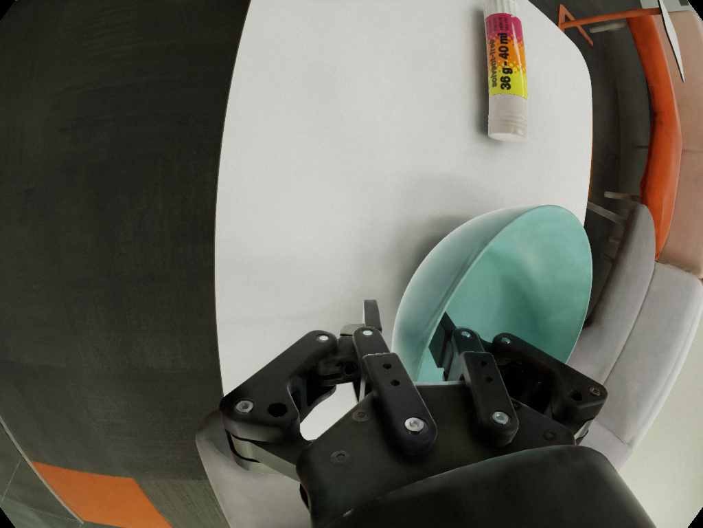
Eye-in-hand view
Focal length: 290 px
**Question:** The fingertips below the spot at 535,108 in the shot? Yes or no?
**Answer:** Yes.

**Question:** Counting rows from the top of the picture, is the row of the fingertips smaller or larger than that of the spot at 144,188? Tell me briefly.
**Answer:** The row number is larger for the fingertips.

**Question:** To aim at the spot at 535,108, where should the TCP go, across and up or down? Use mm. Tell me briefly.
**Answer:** I'd say 131 mm right and 150 mm up.

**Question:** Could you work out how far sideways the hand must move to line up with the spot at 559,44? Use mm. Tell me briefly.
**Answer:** Just about 187 mm right.

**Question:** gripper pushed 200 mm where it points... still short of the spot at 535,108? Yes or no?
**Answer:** No.

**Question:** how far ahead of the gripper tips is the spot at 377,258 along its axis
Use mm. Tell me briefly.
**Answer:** Around 20 mm to go.

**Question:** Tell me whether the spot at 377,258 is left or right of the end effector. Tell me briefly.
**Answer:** I'm going with left.

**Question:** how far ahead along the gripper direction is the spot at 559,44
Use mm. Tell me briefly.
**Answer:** That'd be 95 mm.

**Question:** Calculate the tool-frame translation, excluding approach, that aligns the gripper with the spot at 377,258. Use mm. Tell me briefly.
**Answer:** It's 13 mm left and 29 mm up.

